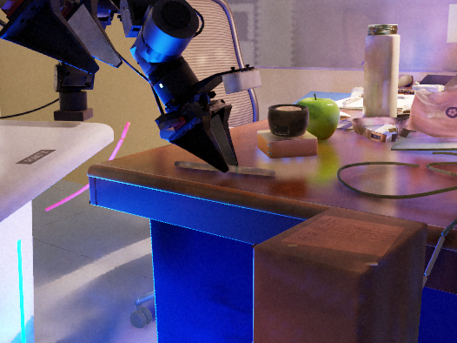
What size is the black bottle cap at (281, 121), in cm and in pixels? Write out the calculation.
Physical size: about 6.1 cm
Edges: (267, 121), (308, 121)
Apparent size = 308 - 267 = 41 px
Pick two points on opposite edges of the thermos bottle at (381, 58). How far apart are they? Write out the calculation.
Physical size: about 17.3 cm
Edges: (380, 116), (382, 24)
Apparent size = sqrt((382 - 380)^2 + (116 - 24)^2) = 92 px
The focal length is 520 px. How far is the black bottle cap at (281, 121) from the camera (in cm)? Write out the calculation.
Distance = focal length * physical size / apparent size = 520 * 6.1 / 41 = 77.4 cm
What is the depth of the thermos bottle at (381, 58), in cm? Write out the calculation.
Distance = focal length * physical size / apparent size = 520 * 17.3 / 92 = 97.8 cm
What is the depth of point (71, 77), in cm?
111.2
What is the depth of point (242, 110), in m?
1.902
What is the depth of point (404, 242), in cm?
37.8
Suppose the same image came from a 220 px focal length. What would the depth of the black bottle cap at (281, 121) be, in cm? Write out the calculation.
Distance = focal length * physical size / apparent size = 220 * 6.1 / 41 = 32.7 cm
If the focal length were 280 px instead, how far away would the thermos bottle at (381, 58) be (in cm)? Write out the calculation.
Distance = focal length * physical size / apparent size = 280 * 17.3 / 92 = 52.7 cm
